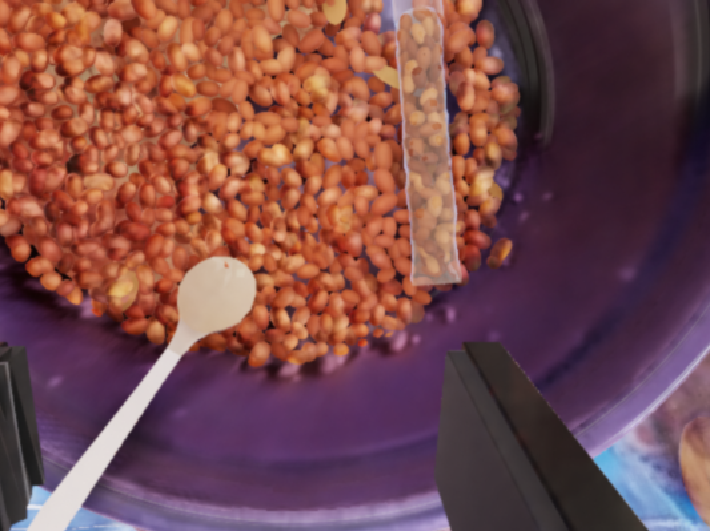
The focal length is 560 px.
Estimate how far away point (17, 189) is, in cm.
23.8
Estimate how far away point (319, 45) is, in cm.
27.0
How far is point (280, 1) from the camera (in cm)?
25.8
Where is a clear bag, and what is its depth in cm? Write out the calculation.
Location: (433, 197)
Edge pixels: (402, 143), (448, 140)
Span in pixels = √((448 − 402)² + (143 − 140)²) = 46 px
True span ≈ 2.1 cm
Depth = focal length × true span / span in pixels = 560 × 2.1 / 46 = 25.6 cm
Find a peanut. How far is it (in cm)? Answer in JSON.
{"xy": [124, 13], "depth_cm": 24.3}
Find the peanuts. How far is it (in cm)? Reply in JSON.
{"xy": [60, 167], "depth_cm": 24.3}
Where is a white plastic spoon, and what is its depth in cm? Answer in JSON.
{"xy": [225, 298], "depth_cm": 25.4}
